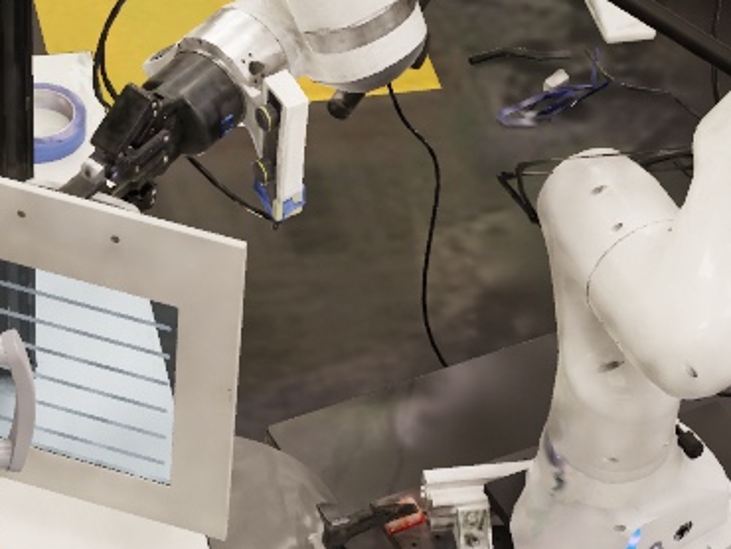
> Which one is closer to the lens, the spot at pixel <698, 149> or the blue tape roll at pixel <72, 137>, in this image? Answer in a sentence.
The closer one is the spot at pixel <698, 149>.
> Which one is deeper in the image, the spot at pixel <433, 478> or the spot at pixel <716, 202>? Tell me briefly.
the spot at pixel <433, 478>
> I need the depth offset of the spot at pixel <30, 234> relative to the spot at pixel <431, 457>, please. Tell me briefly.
Close to -0.53 metres.
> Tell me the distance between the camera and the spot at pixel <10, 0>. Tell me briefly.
Roughly 2.10 metres.
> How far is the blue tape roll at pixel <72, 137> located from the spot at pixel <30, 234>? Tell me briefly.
Roughly 0.63 metres.
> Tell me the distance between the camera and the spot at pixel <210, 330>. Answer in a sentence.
It's about 2.03 metres away.
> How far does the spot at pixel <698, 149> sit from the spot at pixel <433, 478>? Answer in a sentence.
I get 0.49 metres.
